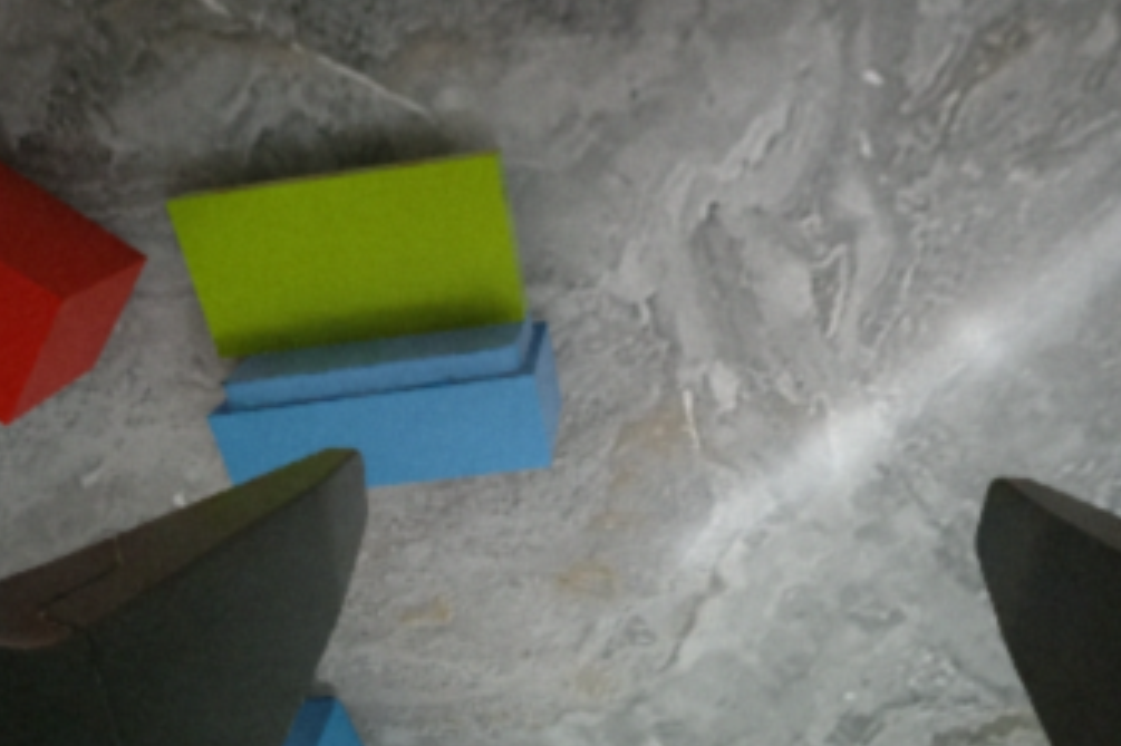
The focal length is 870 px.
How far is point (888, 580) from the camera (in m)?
0.21
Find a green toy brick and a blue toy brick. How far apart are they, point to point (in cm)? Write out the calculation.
Green toy brick: pixel (413, 259), depth ≈ 16.8 cm
Blue toy brick: pixel (399, 429), depth ≈ 16.6 cm
Gap in the image plane ≈ 3.3 cm
Depth gap = 16.8 - 16.6 = 0.2 cm
Straight-line distance = √(gap in the image plane² + depth gap²) = √(3.3² + 0.2²) = 3.3 cm
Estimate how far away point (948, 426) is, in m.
0.19
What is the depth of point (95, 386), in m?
0.20
